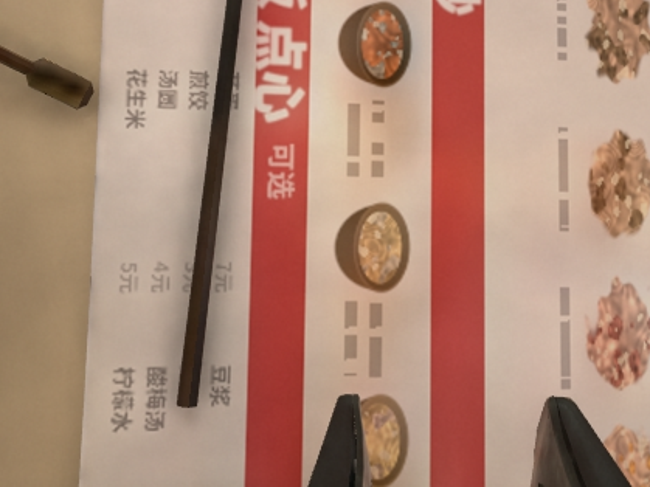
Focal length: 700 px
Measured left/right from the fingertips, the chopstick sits 6.7cm to the left.
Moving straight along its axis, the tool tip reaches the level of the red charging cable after 12.8cm.
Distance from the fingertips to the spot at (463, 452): 13.5cm.
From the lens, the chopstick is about 22.1cm away.
